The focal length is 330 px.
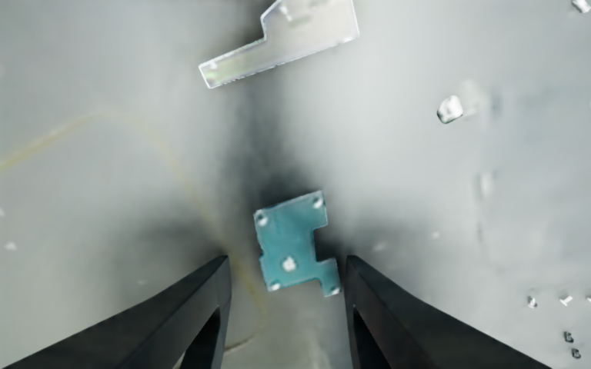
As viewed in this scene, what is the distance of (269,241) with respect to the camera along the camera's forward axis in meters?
0.092

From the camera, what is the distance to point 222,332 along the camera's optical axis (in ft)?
0.288

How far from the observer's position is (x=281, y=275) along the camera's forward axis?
0.317 feet

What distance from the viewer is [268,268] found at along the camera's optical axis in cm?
9.6

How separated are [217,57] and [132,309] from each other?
0.055 metres

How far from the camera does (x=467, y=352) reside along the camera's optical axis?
0.142 ft

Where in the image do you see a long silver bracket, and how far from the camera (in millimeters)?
(302, 31), 75 millimeters

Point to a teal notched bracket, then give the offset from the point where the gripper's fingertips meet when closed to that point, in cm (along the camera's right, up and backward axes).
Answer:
[301,216], offset (0.4, 1.8, 1.0)

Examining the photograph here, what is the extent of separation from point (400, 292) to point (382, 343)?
0.033ft

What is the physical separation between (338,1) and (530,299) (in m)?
0.101

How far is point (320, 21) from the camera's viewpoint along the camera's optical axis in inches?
2.91

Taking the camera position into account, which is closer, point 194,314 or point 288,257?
point 194,314

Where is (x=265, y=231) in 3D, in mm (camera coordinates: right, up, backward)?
(-8, -13, -91)

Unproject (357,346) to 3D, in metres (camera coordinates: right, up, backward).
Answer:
(0.015, -0.039, -0.081)

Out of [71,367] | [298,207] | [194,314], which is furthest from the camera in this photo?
[298,207]

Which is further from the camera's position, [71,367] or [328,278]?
[328,278]

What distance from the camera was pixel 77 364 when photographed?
41mm

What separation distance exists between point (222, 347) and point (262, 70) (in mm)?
71

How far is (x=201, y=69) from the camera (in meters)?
0.077
